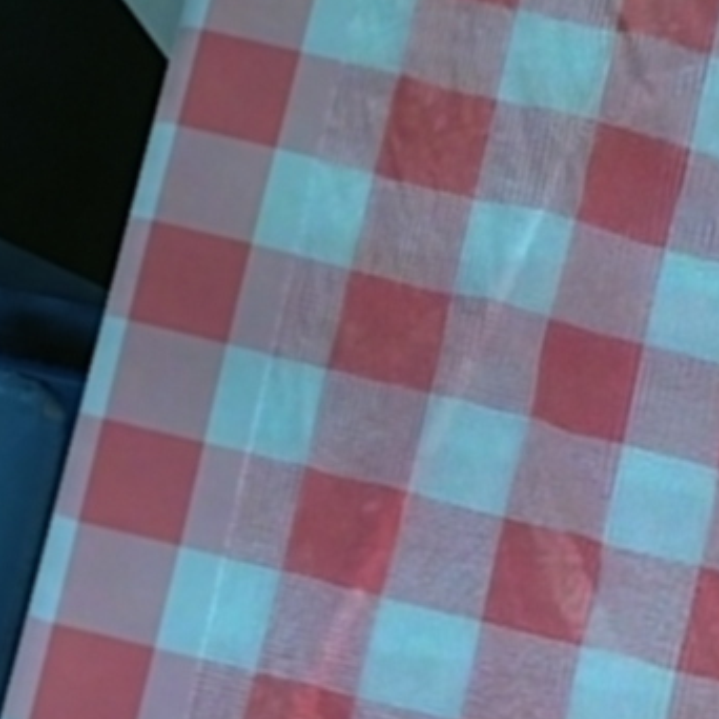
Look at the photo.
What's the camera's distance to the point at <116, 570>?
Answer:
approx. 0.271 m
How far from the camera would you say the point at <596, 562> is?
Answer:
approx. 0.254 m
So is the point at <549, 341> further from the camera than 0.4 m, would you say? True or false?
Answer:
false
